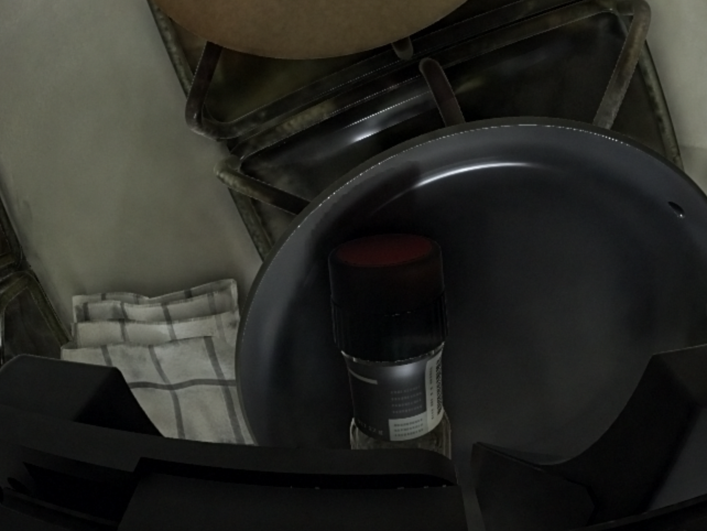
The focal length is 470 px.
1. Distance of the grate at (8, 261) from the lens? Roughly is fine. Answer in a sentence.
From the viewpoint of this photo, the grate at (8, 261) is 26cm away.
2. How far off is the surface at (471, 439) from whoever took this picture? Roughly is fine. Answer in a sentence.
The estimated depth of the surface at (471, 439) from the camera is 22cm.
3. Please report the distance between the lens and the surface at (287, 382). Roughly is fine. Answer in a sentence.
The z-distance from the camera to the surface at (287, 382) is 20cm.
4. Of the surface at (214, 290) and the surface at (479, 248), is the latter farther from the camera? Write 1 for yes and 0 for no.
0
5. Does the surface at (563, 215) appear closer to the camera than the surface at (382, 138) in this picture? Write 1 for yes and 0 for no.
1
